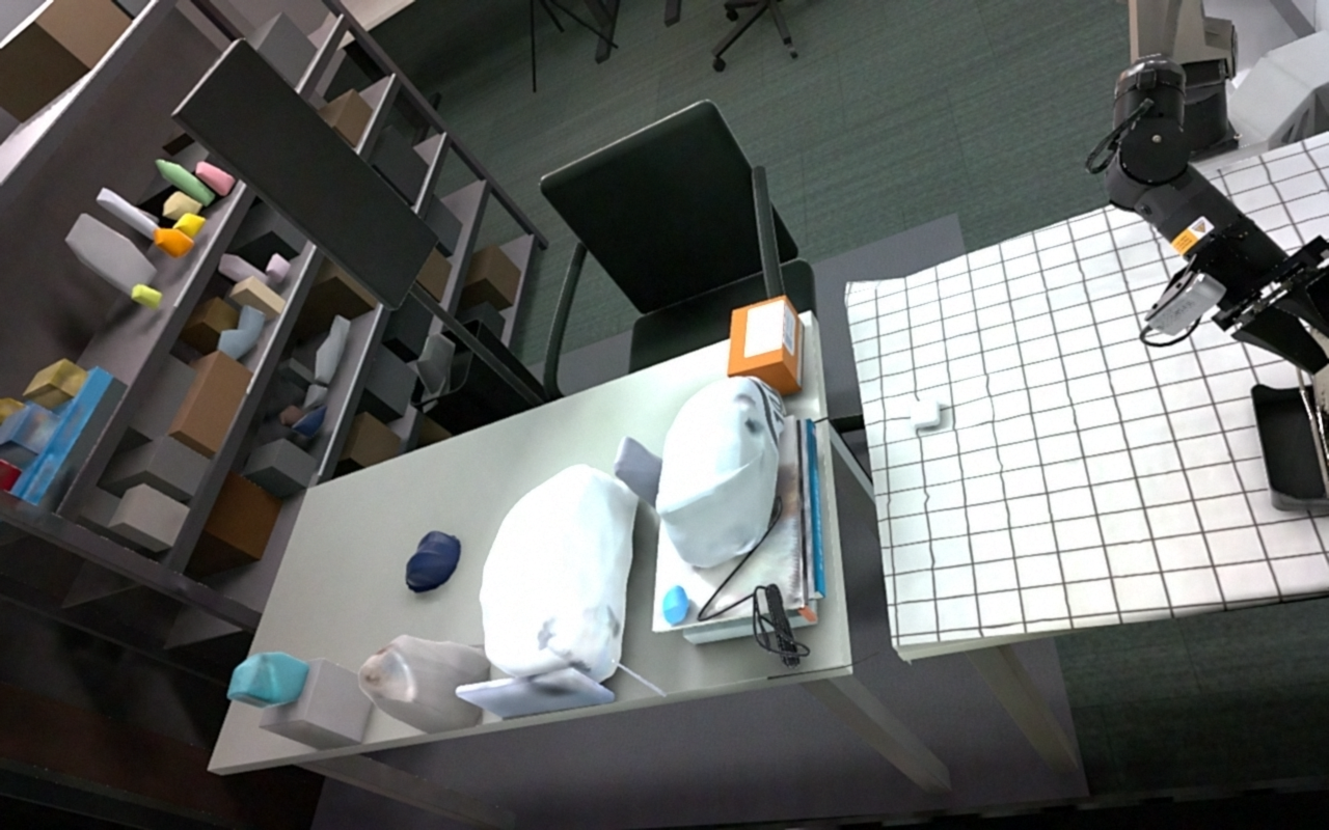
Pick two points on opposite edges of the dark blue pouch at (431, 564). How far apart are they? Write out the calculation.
True span ≈ 11.7 cm
Endpoints: (415, 593), (449, 535)
Span in the image = √((449 - 415)² + (593 - 535)²) = 67 px
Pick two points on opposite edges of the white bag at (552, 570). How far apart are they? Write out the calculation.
True span ≈ 20.4 cm
Endpoints: (486, 563), (627, 580)
Span in the image = √((627 - 486)² + (580 - 563)²) = 142 px
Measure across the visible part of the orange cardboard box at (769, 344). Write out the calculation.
True span ≈ 11.8 cm
Endpoints: (729, 343), (803, 346)
Span in the image = √((803 - 729)² + (346 - 343)²) = 74 px
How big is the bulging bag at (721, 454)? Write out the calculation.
True span ≈ 26.6 cm
Endpoints: (704, 567), (733, 377)
Span in the image = √((733 - 704)² + (567 - 377)²) = 192 px
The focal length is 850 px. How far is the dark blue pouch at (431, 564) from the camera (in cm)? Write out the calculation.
Distance from the camera = focal length × true span / span in the image = 850 × 11.7 / 67 = 148.4 cm
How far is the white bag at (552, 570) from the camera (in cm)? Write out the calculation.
Distance from the camera = focal length × true span / span in the image = 850 × 20.4 / 142 = 122.1 cm
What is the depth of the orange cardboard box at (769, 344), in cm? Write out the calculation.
Distance from the camera = focal length × true span / span in the image = 850 × 11.8 / 74 = 135.5 cm
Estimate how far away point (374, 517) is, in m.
1.696
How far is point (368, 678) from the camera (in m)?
1.151
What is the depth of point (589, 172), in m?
1.807
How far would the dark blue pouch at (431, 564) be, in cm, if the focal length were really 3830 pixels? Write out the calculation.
Distance from the camera = focal length × true span / span in the image = 3830 × 11.7 / 67 = 668.8 cm
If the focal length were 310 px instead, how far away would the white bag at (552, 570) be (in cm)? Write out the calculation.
Distance from the camera = focal length × true span / span in the image = 310 × 20.4 / 142 = 44.5 cm
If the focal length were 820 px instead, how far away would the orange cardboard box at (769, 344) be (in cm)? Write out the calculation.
Distance from the camera = focal length × true span / span in the image = 820 × 11.8 / 74 = 130.8 cm
